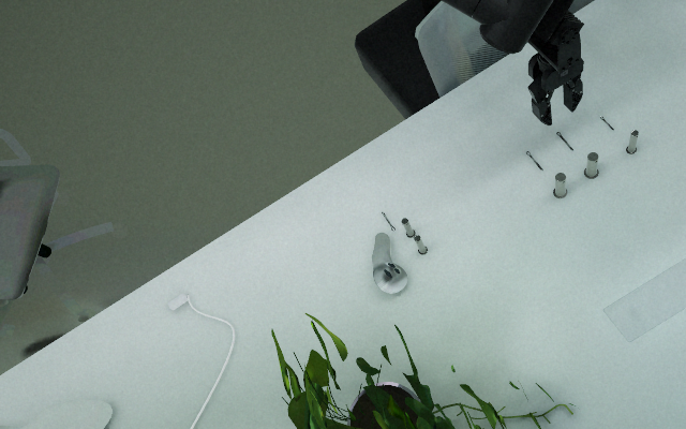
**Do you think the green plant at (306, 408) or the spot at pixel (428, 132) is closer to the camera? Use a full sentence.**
When the green plant at (306, 408) and the spot at pixel (428, 132) are compared by distance to the camera, the closer is the green plant at (306, 408).

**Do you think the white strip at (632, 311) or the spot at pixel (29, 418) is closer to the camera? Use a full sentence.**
When the white strip at (632, 311) and the spot at pixel (29, 418) are compared by distance to the camera, the closer is the white strip at (632, 311).

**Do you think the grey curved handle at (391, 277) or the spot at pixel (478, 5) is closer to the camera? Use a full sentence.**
When the grey curved handle at (391, 277) and the spot at pixel (478, 5) are compared by distance to the camera, the closer is the spot at pixel (478, 5).

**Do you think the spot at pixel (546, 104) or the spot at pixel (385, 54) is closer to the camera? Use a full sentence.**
When the spot at pixel (546, 104) and the spot at pixel (385, 54) are compared by distance to the camera, the closer is the spot at pixel (546, 104).

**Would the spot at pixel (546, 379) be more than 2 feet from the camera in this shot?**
yes

